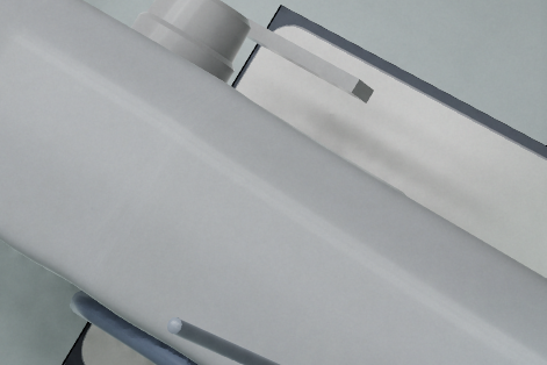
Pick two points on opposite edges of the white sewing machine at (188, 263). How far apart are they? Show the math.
True size ~ 8.5 cm
Endpoints: (135, 351), (278, 116)
Size in pixels = sqrt((278 - 135)**2 + (351 - 116)**2) = 275 px
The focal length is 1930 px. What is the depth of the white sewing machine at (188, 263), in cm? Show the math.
Distance = focal length * true size / size in pixels = 1930 * 8.5 / 275 = 59.7 cm
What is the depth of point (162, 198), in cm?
60.2
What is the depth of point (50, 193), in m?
0.623
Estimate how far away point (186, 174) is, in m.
0.600
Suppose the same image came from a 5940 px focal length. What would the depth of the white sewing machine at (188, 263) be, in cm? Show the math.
Distance = focal length * true size / size in pixels = 5940 * 8.5 / 275 = 183.6 cm
